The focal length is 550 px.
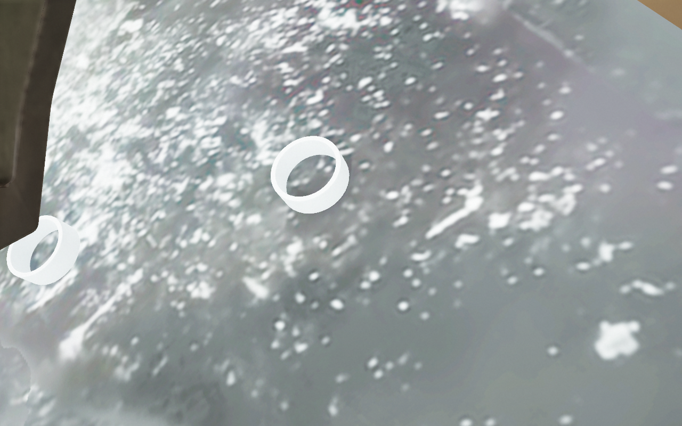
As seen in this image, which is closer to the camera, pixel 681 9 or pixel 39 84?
pixel 39 84

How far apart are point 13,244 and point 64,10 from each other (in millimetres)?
79

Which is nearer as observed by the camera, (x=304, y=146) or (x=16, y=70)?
(x=16, y=70)

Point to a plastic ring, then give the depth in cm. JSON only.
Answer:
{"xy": [17, 257], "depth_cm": 17.1}

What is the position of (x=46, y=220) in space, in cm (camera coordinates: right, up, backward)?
(-9.2, -0.2, -17.1)

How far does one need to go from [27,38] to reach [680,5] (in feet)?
0.800

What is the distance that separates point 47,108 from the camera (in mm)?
136

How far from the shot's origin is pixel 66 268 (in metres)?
0.167

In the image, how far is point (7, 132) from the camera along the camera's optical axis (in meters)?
0.130

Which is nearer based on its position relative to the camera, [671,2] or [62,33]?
[62,33]

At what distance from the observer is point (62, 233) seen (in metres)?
0.165

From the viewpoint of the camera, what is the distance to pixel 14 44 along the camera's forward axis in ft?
0.420

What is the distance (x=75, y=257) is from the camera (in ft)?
0.555

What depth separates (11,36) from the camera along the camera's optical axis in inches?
5.04

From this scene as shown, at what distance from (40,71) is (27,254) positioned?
0.071 metres

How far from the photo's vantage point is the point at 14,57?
128 mm

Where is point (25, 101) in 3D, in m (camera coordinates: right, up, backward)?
(-0.074, 0.026, -0.129)

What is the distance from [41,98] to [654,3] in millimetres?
251
